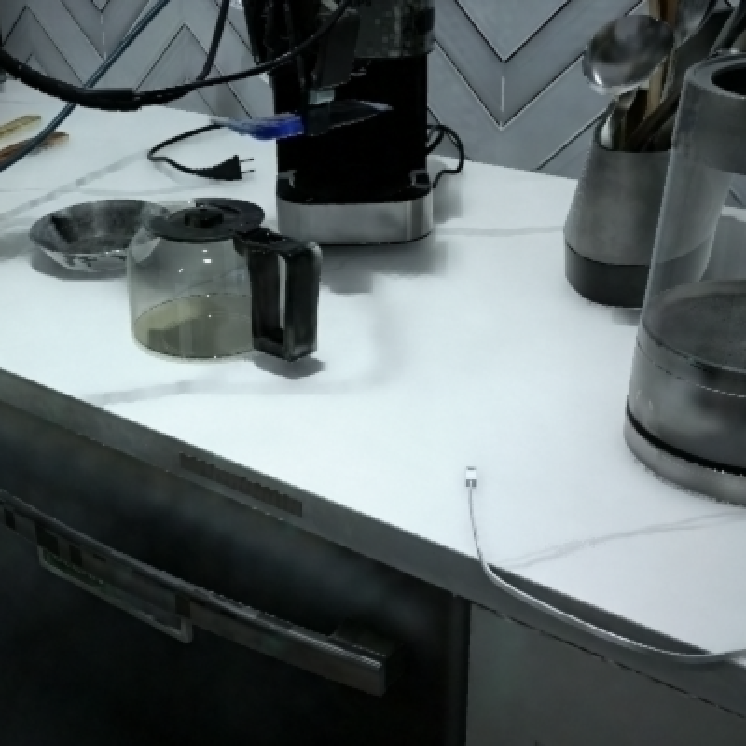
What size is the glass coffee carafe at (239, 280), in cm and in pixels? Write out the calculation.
Actual size ≈ 15.0 cm
Edge pixels: (127, 280), (320, 280)
Size in the image = 320 - 127 = 193 px
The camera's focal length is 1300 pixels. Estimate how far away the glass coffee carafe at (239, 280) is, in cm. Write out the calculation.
Distance = focal length · actual size / size in the image = 1300 · 15.0 / 193 = 101.0 cm
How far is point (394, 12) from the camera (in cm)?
108.4
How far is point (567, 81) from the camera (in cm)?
128.4
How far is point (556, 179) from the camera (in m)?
1.320
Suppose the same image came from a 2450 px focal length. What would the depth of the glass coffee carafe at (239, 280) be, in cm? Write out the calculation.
Distance = focal length · actual size / size in the image = 2450 · 15.0 / 193 = 190.4 cm
